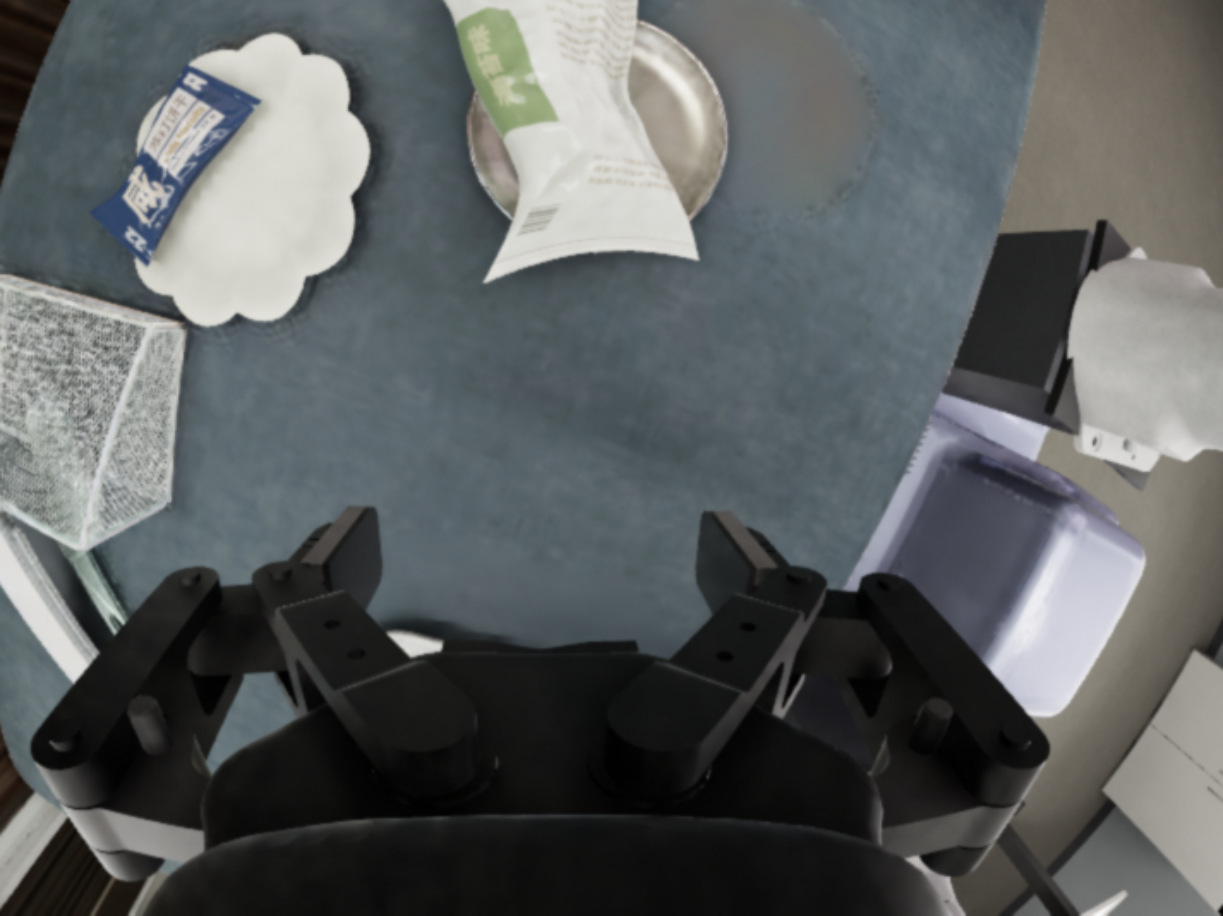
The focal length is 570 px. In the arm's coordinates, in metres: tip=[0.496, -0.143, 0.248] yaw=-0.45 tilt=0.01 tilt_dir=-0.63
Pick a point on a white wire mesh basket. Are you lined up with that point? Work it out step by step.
White wire mesh basket: at (7, 280)
Going straight down, the gripper lands at: (537, 414)
Offset right in the picture ≈ -0.378 m
Offset up in the picture ≈ 0.095 m
Picture right, in the arm's axes = (cos(yaw), sin(yaw)) = (cos(-0.45), sin(-0.45)) = (0.900, -0.435)
Picture up, in the arm's axes = (-sin(yaw), cos(yaw)) = (0.435, 0.900)
Move = offset right · picture right + offset up · picture up = -0.378 · (0.900, -0.435) + 0.095 · (0.435, 0.900) = (-0.299, 0.250) m
Target = tip + move = (0.496, -0.143) + (-0.299, 0.250) = (0.197, 0.107) m
Distance to move = √((-0.299)² + 0.250²) = 0.390 m
Lined up (within 0.02 m)? 0.390 ≥ 0.02, so no
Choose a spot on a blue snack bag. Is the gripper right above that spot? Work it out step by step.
Blue snack bag: at (191, 119)
Going straight down, the gripper lands at: (537, 414)
Offset right in the picture ≈ -0.193 m
Offset up in the picture ≈ 0.168 m
Picture right, in the arm's axes = (cos(yaw), sin(yaw)) = (cos(-0.45), sin(-0.45)) = (0.900, -0.435)
Picture up, in the arm's axes = (-sin(yaw), cos(yaw)) = (0.435, 0.900)
Move = offset right · picture right + offset up · picture up = -0.193 · (0.900, -0.435) + 0.168 · (0.435, 0.900) = (-0.101, 0.235) m
Target = tip + move = (0.496, -0.143) + (-0.101, 0.235) = (0.395, 0.092) m
Distance to move = √((-0.101)² + 0.235²) = 0.256 m
Lined up (within 0.02 m)? 0.256 ≥ 0.02, so no
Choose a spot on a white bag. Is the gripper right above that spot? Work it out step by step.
White bag: at (578, 117)
Going straight down, the gripper lands at: (537, 414)
Offset right in the picture ≈ 0.015 m
Offset up in the picture ≈ 0.142 m
Picture right, in the arm's axes = (cos(yaw), sin(yaw)) = (cos(-0.45), sin(-0.45)) = (0.900, -0.435)
Picture up, in the arm's axes = (-sin(yaw), cos(yaw)) = (0.435, 0.900)
Move = offset right · picture right + offset up · picture up = 0.015 · (0.900, -0.435) + 0.142 · (0.435, 0.900) = (0.075, 0.121) m
Target = tip + move = (0.496, -0.143) + (0.075, 0.121) = (0.571, -0.022) m
Distance to move = √(0.075² + 0.121²) = 0.142 m
Lined up (within 0.02 m)? 0.142 ≥ 0.02, so no
